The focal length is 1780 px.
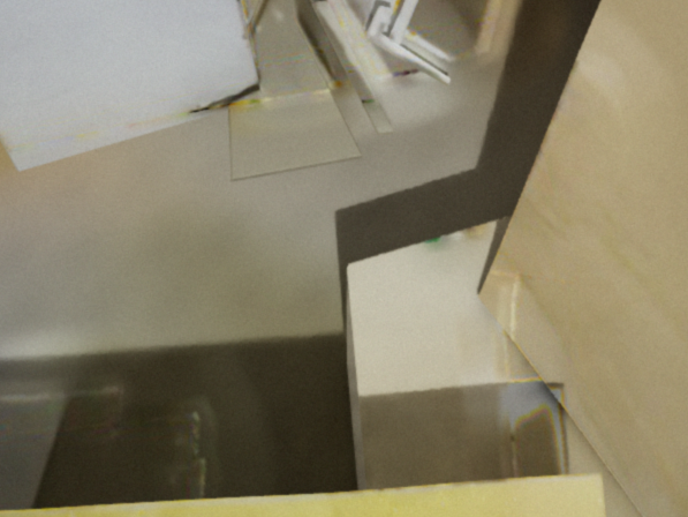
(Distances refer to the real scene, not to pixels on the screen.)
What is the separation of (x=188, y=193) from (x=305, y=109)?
0.546 feet

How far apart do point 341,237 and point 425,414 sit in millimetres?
418

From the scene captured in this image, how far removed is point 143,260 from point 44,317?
12.6cm

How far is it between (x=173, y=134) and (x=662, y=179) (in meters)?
0.694

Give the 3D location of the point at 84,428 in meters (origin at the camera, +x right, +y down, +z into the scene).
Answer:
(-0.277, 0.181, 1.899)

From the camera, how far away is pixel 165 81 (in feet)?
6.374

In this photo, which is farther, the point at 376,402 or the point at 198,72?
the point at 198,72

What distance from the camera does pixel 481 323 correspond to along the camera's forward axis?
5.409ft

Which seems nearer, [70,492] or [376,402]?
[376,402]

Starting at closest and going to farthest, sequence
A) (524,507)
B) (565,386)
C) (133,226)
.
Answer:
(524,507) < (565,386) < (133,226)

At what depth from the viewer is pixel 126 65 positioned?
74.39 inches

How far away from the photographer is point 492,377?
5.345 feet

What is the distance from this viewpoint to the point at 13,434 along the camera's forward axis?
1893mm

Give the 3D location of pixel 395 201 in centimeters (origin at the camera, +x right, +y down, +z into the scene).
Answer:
(5.9, -6.4, 201.1)

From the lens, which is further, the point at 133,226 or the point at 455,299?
the point at 133,226

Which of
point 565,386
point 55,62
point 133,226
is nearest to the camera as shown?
point 565,386

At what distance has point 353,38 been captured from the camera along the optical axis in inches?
81.95

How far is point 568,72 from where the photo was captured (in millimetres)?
2082

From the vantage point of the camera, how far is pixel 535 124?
2055 millimetres

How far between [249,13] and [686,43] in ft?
2.426

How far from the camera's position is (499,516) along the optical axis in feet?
4.229

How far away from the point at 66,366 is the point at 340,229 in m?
0.339

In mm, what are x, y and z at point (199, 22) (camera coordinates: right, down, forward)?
(-151, -247, 1867)
